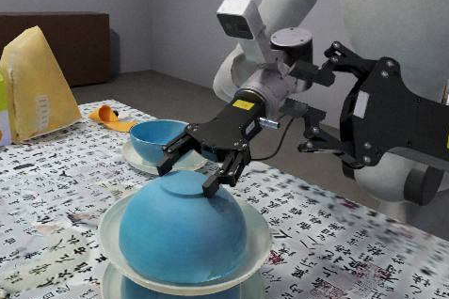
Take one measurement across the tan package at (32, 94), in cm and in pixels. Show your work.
True size ~ 23.3 cm
Edges: (10, 42), (49, 132)
Apparent size = sqrt((49 - 10)**2 + (132 - 42)**2) = 98 px
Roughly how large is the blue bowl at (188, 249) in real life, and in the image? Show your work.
True size ~ 13.9 cm
Edges: (119, 226), (246, 226)
Apparent size = 246 - 119 = 127 px
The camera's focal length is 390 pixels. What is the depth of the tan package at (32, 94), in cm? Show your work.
Depth = focal length * true size / apparent size = 390 * 23.3 / 98 = 92.7 cm
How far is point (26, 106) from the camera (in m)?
0.912
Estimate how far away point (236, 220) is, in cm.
42.0
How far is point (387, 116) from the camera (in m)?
0.295
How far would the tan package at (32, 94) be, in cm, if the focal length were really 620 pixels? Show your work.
Depth = focal length * true size / apparent size = 620 * 23.3 / 98 = 147.4 cm
